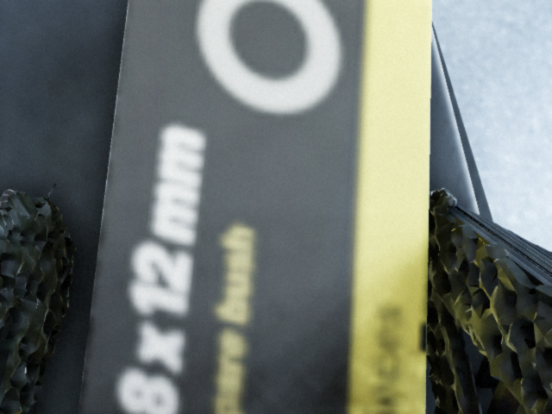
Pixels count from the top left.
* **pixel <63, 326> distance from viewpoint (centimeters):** 9.9
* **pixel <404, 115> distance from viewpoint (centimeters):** 7.6
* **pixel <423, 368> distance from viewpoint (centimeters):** 7.1
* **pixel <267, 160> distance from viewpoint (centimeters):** 7.6
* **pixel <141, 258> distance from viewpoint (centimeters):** 7.4
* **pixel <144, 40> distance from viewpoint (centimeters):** 7.9
